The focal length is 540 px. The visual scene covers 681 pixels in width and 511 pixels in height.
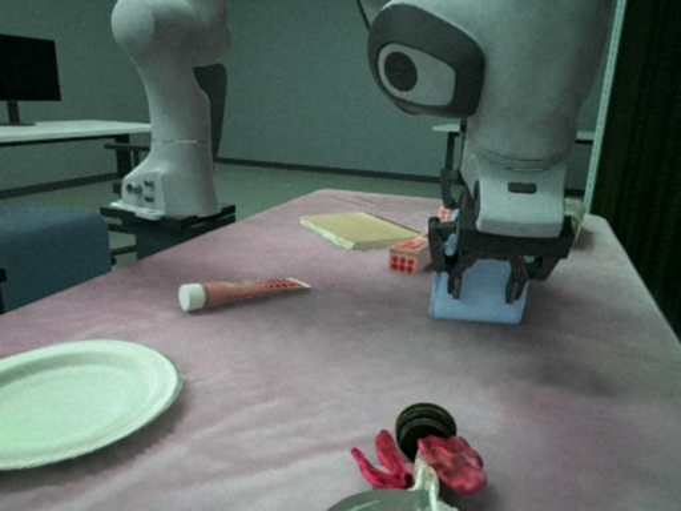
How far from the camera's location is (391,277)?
2.494 feet

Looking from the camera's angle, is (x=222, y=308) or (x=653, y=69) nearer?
(x=222, y=308)

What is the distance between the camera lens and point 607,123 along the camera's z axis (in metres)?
1.35

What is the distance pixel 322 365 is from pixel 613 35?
1.23 metres

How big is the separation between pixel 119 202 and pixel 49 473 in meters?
0.82

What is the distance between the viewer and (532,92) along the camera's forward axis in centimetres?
37.9

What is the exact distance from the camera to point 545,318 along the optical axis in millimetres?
636

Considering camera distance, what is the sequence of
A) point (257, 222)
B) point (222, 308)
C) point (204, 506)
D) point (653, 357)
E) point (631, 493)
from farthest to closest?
point (257, 222), point (222, 308), point (653, 357), point (631, 493), point (204, 506)

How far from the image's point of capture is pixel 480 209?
0.42 meters

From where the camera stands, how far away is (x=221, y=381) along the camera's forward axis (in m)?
0.47

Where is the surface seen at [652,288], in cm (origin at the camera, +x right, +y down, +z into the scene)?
(80.6, 8.4, 138.4)

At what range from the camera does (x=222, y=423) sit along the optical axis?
0.41m

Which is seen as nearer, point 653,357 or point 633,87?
point 653,357

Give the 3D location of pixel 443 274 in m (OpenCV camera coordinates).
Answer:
(0.118, 0.022, 0.615)

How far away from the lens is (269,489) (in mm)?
347

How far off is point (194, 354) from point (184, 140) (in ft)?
1.90

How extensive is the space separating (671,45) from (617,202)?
0.38 metres
